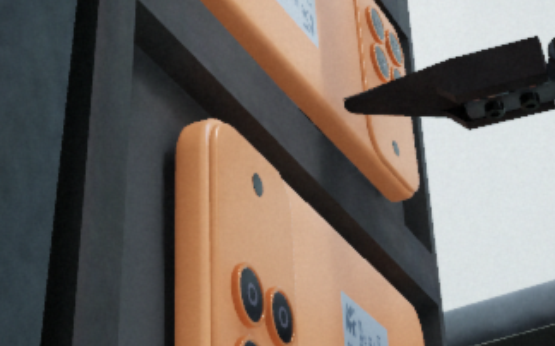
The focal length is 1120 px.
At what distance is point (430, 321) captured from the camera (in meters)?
0.412

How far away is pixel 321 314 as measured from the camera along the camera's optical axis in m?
0.300

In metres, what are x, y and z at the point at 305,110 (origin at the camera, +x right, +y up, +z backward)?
(0.009, 0.019, -0.347)

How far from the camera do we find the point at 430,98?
12.80 inches

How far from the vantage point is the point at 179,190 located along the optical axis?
25.3cm

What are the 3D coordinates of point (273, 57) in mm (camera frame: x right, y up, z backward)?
(-1, 33, -322)

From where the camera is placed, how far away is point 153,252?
24.4 centimetres

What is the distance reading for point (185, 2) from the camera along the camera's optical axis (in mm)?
270

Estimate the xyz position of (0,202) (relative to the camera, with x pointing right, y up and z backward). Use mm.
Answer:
(-41, -4, -167)

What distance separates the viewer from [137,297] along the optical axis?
23.3 cm

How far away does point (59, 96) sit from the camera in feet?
0.615

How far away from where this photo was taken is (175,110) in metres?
0.272

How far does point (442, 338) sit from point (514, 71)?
0.132 m
